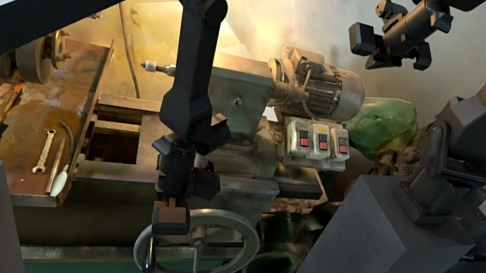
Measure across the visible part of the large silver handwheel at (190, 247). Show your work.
Physical size ≈ 27.6 cm
Endpoints: (135, 261), (257, 231)
Size in pixels = √((257 − 135)² + (261 − 231)²) = 126 px
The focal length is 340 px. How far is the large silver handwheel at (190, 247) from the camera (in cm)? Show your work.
Depth = focal length × physical size ÷ size in pixels = 340 × 27.6 ÷ 126 = 74.5 cm
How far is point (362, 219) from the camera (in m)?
0.541
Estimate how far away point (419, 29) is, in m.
0.604
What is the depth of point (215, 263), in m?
1.036
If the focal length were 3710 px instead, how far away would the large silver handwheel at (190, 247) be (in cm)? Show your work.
Depth = focal length × physical size ÷ size in pixels = 3710 × 27.6 ÷ 126 = 812.7 cm
